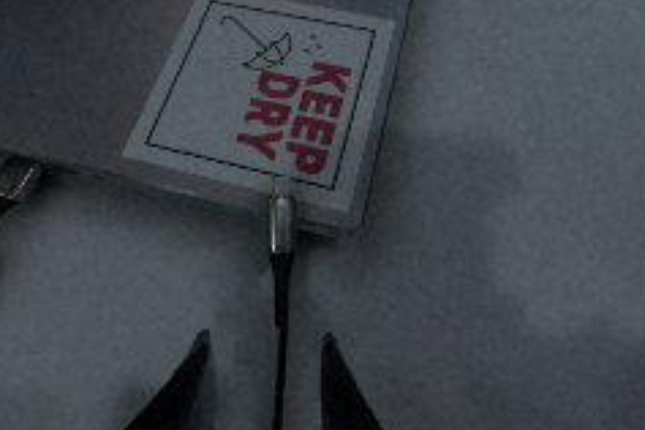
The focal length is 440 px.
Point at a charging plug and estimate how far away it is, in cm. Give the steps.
Pixel: (278, 213)
Edges: (281, 176), (281, 328)
Span in pixels = 328 - 176 = 152 px
Physical span ~ 5.1 cm
Depth = focal length * physical span / span in pixels = 440 * 5.1 / 152 = 14.8 cm
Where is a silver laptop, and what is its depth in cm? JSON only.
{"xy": [55, 39], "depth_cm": 19.4}
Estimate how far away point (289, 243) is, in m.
0.15
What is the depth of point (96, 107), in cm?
17.9
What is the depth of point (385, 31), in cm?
18.6
